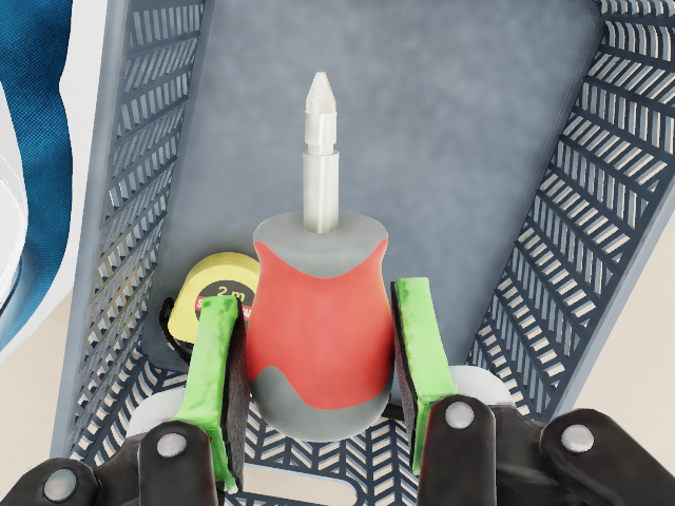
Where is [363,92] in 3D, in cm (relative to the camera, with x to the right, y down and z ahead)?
(1.4, -8.8, 34.8)

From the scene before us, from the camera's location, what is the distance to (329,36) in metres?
0.335

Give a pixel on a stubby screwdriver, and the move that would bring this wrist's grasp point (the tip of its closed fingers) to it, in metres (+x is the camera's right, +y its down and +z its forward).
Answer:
[338,364], offset (0.004, 0.006, -0.027)

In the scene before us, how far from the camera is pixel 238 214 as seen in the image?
37.2 centimetres

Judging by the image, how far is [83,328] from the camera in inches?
10.20

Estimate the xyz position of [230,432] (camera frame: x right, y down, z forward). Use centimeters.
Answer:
(-2.0, 3.4, 12.1)

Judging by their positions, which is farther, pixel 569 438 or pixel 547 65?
pixel 547 65

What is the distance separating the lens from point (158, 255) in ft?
1.234

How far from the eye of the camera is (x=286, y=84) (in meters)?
0.344

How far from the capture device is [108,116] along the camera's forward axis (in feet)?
0.742

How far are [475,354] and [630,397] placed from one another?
0.129 meters

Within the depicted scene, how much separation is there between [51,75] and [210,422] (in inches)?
8.59

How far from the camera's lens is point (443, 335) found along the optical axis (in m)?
0.415

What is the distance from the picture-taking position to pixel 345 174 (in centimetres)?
36.6

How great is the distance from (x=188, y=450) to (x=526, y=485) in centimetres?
5.7

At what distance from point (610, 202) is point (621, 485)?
0.227 metres

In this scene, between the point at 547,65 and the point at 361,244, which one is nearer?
the point at 361,244

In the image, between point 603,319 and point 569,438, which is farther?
point 603,319
